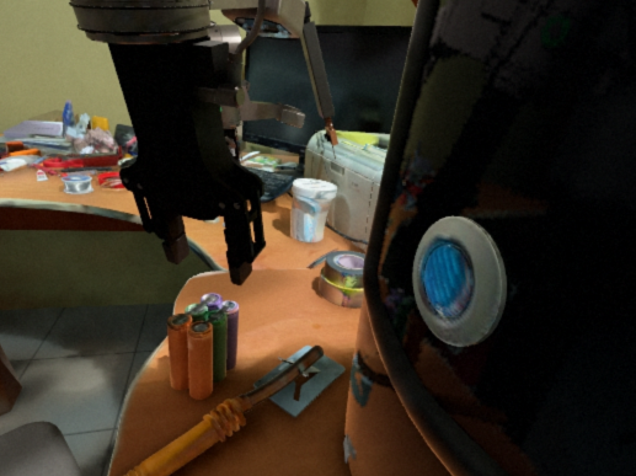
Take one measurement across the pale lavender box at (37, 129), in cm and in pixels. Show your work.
Real size ≈ 13.5 cm
Edges: (10, 129), (63, 129)
Size in the image = 63 - 10 = 53 px
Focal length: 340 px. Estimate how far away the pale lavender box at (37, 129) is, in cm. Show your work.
Depth = focal length × real size / size in the image = 340 × 13.5 / 53 = 86.6 cm
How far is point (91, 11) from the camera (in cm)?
13.6
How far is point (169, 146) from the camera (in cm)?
19.0
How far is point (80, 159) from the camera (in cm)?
86.5
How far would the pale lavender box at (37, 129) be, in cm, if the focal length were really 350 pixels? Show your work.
Depth = focal length × real size / size in the image = 350 × 13.5 / 53 = 89.2 cm
